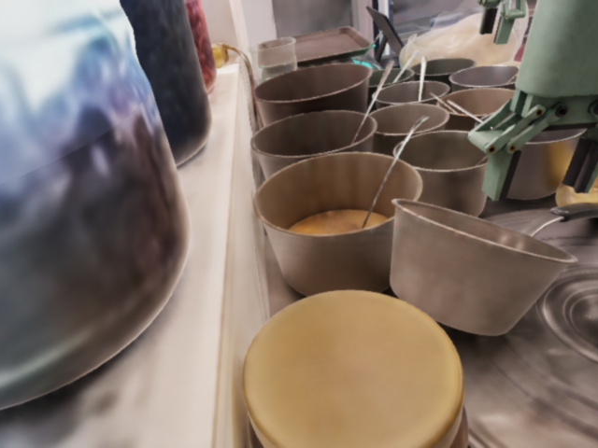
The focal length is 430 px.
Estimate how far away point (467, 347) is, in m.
0.39
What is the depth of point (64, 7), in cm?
15.5
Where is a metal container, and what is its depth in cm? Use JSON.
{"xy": [453, 284], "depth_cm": 33.2}
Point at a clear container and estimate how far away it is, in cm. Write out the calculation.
Location: (268, 61)
Edge pixels: (252, 65), (295, 53)
Span in the image = sqrt((295 - 252)**2 + (65 - 53)**2) = 45 px
Physical span ~ 9.6 cm
Depth = focal length * physical span / span in the image = 430 * 9.6 / 45 = 91.7 cm
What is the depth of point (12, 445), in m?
0.18
